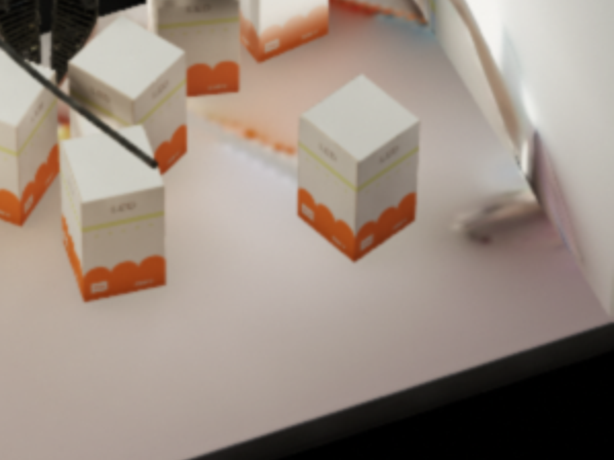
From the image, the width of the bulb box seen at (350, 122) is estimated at 0.07 meters.
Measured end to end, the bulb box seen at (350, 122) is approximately 0.11 meters.
